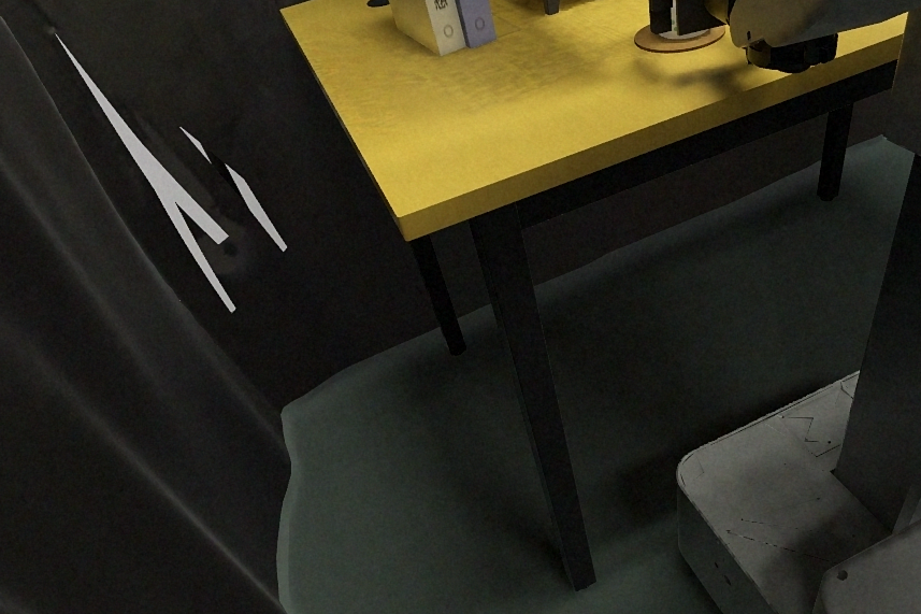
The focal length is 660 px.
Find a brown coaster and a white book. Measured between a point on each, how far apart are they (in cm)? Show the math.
Brown coaster: pixel (659, 45), depth ≈ 72.5 cm
White book: pixel (430, 23), depth ≈ 79.2 cm
Difference across the image ≈ 26.9 cm
Depth difference = 79.2 − 72.5 = 6.7 cm
Distance = √(difference across the image² + depth difference²) = √(26.9² + 6.7²) = 27.7 cm
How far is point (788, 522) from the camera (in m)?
0.869
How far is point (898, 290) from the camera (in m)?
0.660
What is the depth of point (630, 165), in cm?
64.0
